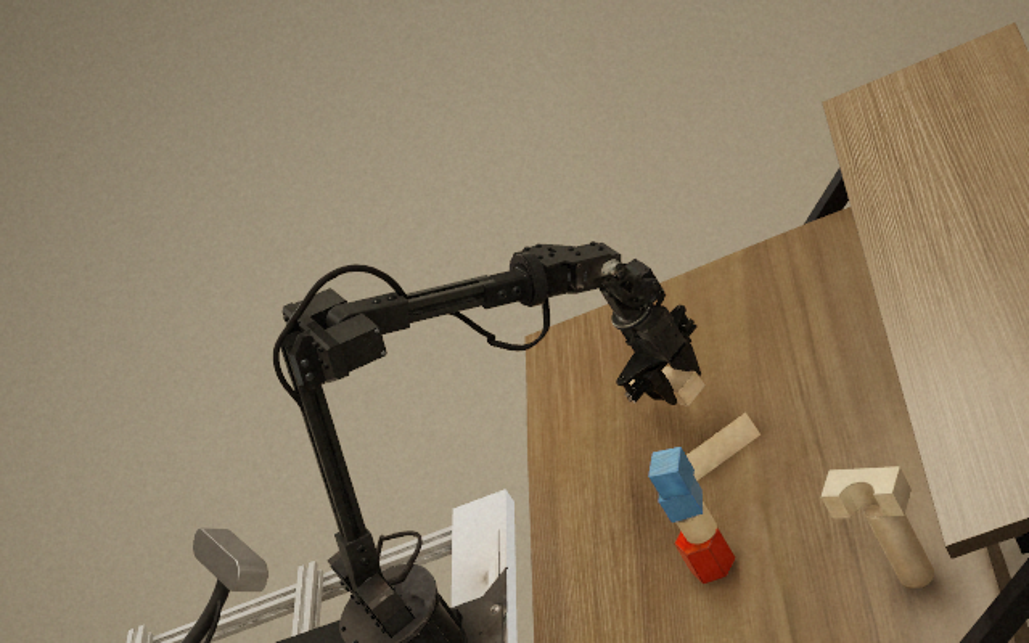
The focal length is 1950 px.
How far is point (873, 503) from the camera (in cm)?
157.4
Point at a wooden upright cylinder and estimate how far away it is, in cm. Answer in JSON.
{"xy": [907, 552], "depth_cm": 158.7}
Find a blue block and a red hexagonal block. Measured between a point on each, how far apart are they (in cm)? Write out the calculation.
Blue block: at (676, 513), depth ≈ 169.1 cm
Red hexagonal block: at (716, 555), depth ≈ 171.0 cm
Difference across the image ≈ 5.3 cm
Depth difference = 171.0 - 169.1 = 1.9 cm
Distance = sqrt(difference across the image^2 + depth difference^2) = sqrt(5.3^2 + 1.9^2) = 5.6 cm
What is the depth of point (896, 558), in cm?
159.2
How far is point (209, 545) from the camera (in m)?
1.493
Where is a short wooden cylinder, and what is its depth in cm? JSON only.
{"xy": [706, 529], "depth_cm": 170.2}
